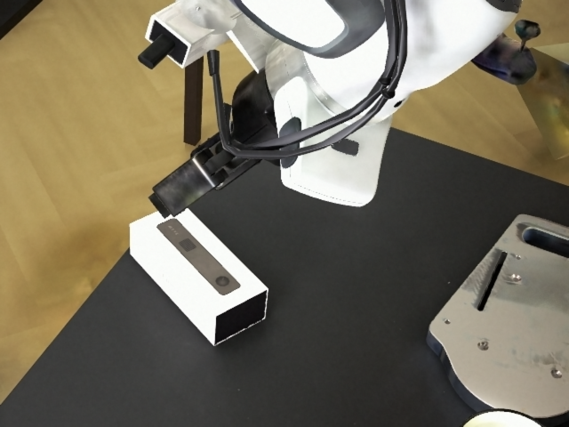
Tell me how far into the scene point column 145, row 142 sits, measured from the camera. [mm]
2406
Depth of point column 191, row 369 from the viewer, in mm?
1017
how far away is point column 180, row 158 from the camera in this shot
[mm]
2375
